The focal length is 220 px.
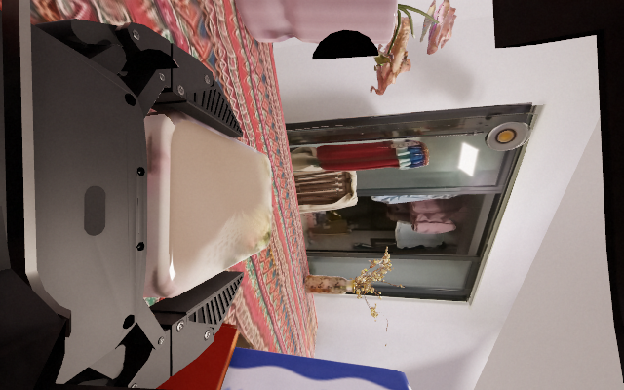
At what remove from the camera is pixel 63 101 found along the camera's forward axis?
2.07 inches

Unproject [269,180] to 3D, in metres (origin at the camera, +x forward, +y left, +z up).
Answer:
(0.253, 0.048, 0.016)

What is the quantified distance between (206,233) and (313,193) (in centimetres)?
167.7

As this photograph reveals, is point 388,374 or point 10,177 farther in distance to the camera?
point 388,374

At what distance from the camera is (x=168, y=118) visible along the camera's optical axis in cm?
11.6

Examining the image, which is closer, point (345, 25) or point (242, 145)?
point (242, 145)

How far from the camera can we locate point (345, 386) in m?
0.215

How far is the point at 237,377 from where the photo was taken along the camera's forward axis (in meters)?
0.221

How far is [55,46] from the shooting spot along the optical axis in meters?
0.051

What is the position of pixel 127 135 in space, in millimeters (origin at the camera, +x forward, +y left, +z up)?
(68, 57, 18)

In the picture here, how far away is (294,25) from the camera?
15.73 inches

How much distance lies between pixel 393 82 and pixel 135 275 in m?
0.622

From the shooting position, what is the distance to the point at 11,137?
21 millimetres

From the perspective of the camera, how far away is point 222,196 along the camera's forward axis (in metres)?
0.162

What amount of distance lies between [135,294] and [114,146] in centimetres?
4.6

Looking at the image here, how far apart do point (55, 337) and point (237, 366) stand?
0.274 m

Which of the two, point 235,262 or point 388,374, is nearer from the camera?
point 235,262
